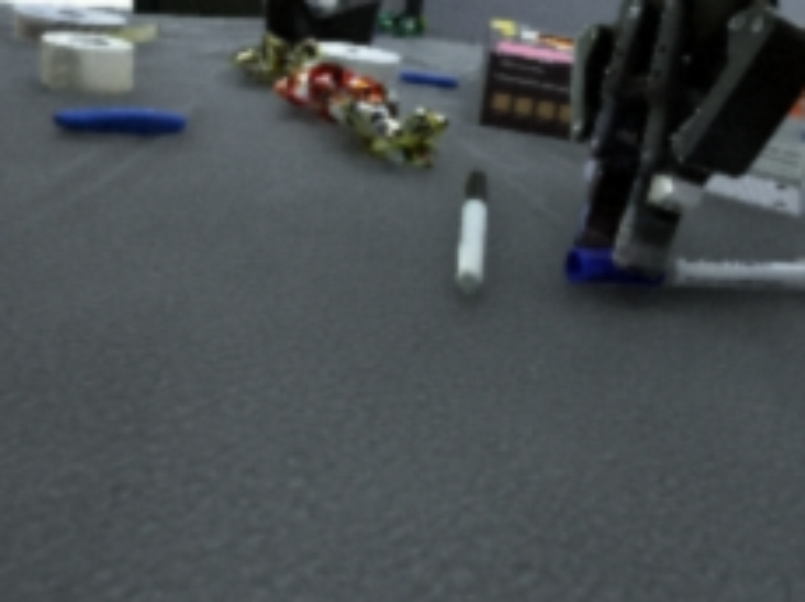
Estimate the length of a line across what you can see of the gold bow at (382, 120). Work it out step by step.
True size ≈ 6.2 cm
Edge pixels: (343, 101), (437, 148)
Apparent size = √((437 - 343)² + (148 - 101)²) = 105 px
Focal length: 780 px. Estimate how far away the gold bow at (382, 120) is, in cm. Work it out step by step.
Depth = focal length × true size / apparent size = 780 × 6.2 / 105 = 46.1 cm
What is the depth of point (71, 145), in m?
0.39
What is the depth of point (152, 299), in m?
0.25
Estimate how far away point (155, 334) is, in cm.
23.6
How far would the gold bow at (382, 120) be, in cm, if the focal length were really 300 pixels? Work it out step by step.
Depth = focal length × true size / apparent size = 300 × 6.2 / 105 = 17.7 cm
